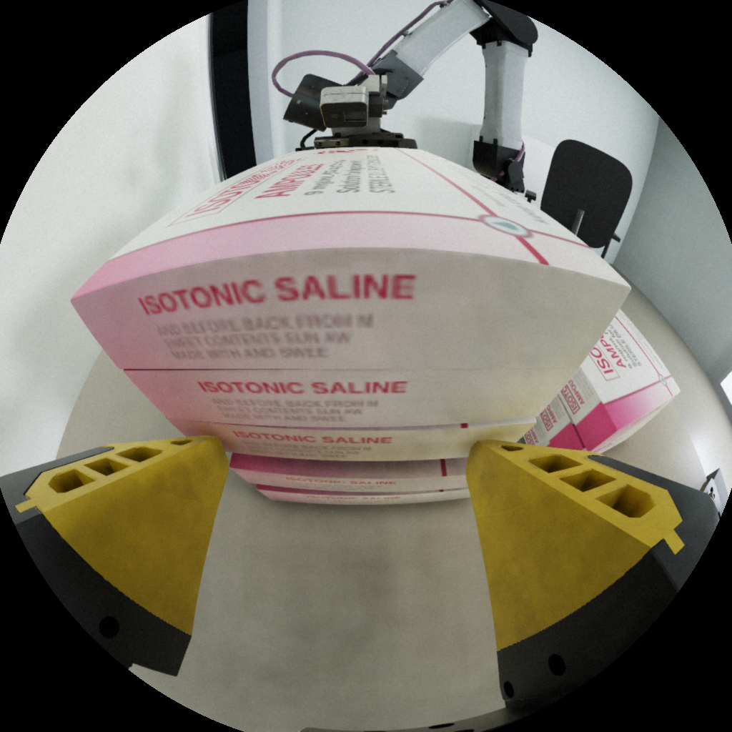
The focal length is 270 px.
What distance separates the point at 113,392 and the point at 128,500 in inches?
9.05

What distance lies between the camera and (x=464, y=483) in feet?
0.350

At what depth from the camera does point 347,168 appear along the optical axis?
75 mm

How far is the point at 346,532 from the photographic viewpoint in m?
0.119

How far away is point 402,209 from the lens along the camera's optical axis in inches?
1.57

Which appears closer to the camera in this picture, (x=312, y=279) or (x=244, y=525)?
(x=312, y=279)

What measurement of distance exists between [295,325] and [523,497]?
0.185 feet

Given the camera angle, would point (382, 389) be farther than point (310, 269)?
Yes

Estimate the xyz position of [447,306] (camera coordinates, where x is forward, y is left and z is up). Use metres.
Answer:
(0.036, -0.012, 0.009)

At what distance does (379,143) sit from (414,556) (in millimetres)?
343

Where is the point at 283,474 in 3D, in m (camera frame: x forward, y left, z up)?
(0.096, 0.033, -0.043)

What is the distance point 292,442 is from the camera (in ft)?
0.235

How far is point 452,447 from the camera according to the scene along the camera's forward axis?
0.075 m

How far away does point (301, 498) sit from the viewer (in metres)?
0.120

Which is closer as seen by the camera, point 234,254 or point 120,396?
point 234,254

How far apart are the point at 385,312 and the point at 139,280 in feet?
0.130

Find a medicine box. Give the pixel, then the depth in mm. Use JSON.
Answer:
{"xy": [384, 496], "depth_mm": 113}

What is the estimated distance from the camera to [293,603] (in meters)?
0.092
